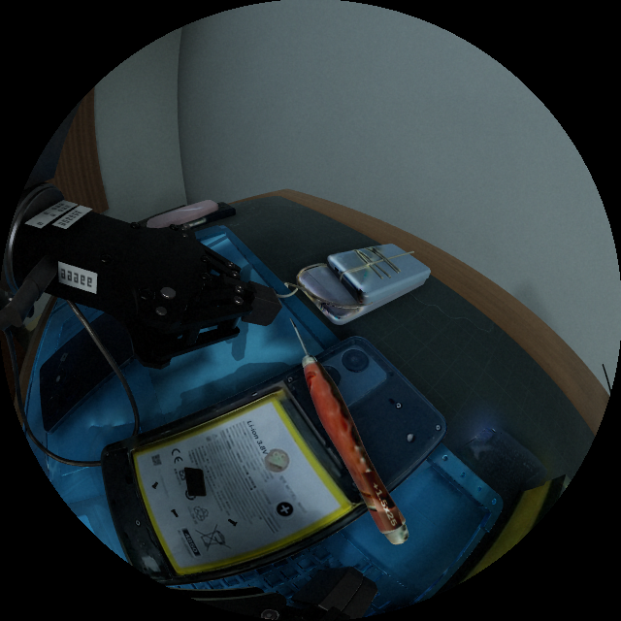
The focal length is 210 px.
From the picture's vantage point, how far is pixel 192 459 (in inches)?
2.63

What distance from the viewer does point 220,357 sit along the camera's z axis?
12.1 cm

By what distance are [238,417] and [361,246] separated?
0.221 meters

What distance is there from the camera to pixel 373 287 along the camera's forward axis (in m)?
0.149

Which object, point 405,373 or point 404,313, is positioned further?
point 404,313

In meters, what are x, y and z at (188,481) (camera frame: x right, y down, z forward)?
(-0.050, 0.070, 0.058)

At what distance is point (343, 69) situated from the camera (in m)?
0.246

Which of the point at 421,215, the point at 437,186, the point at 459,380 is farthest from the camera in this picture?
the point at 421,215

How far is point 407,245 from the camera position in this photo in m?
0.262

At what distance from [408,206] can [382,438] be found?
400mm

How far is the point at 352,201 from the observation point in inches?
17.36

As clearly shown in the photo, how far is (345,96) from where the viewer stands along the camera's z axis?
0.293m

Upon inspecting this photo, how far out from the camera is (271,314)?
0.122m

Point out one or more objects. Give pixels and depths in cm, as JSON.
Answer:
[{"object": "small dark rectangular block", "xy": [194, 474], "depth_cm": 6.0}, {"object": "dark navy phone", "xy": [90, 362], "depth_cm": 9.4}, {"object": "pale blue phone", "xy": [358, 272], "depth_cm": 16.3}, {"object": "pale lavender phone", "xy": [321, 292], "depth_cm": 15.8}, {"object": "open phone", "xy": [269, 464], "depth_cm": 7.0}, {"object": "pink phone", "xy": [197, 210], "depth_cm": 27.8}]

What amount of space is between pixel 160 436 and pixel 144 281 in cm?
7.2

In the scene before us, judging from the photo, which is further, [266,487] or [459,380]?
[459,380]

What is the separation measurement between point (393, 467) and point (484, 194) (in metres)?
0.380

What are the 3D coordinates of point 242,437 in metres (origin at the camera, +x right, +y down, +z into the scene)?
(-0.029, 0.054, 0.077)
